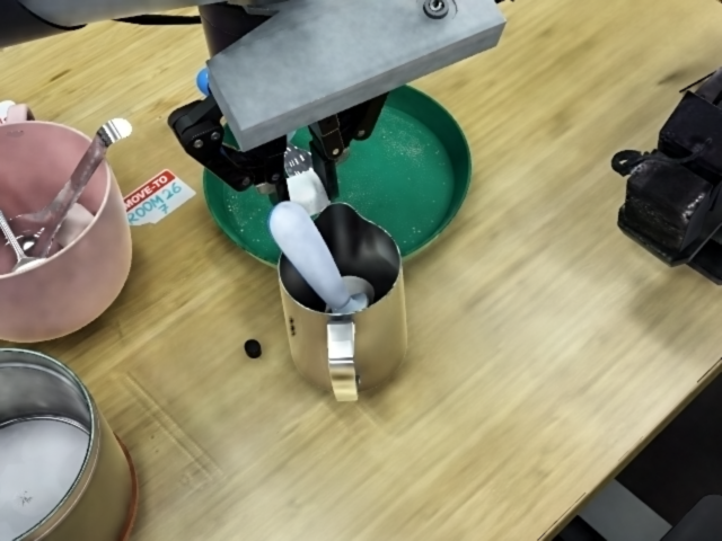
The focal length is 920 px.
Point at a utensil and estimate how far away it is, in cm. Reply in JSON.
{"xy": [310, 248], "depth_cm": 50.2}
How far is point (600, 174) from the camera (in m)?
0.647
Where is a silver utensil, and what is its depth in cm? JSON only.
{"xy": [41, 222], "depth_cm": 60.2}
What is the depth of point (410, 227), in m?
0.621
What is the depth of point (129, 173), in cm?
67.2
